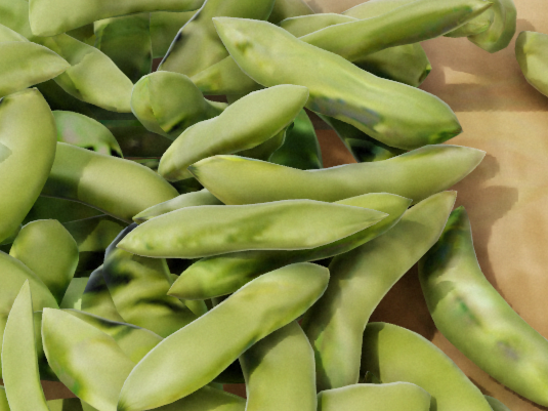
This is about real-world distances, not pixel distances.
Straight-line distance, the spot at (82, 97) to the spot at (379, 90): 0.061 m.
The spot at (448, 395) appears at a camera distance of 0.323 m.
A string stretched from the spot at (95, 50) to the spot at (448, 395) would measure 0.111 m.
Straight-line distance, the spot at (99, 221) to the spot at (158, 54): 0.057 m.
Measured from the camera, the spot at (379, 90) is 0.371 m away.
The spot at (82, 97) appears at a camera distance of 0.382 m.
